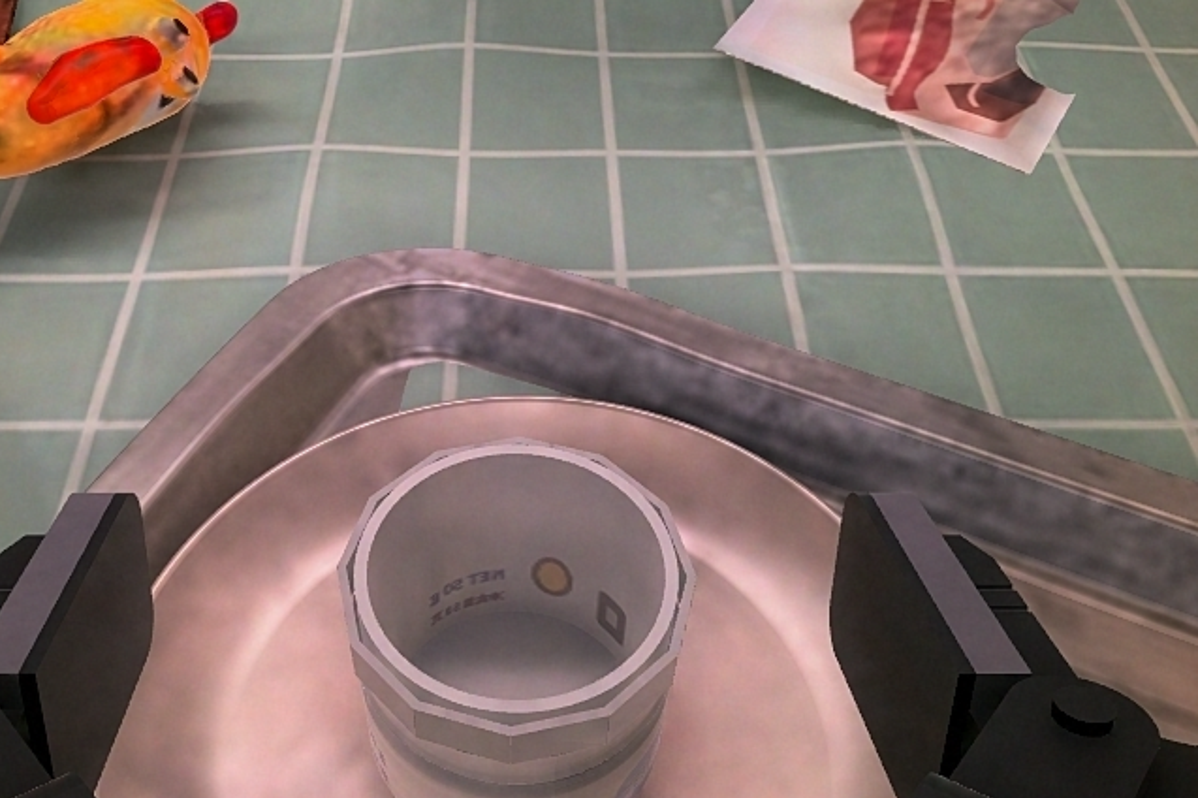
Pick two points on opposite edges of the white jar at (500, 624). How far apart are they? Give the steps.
Physical size ≈ 4.6 cm
Edge pixels: (346, 624), (685, 624)
Size in the image = 685 − 346 = 339 px
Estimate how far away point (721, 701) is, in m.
0.215
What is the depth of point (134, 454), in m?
0.237
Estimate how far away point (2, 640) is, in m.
0.118
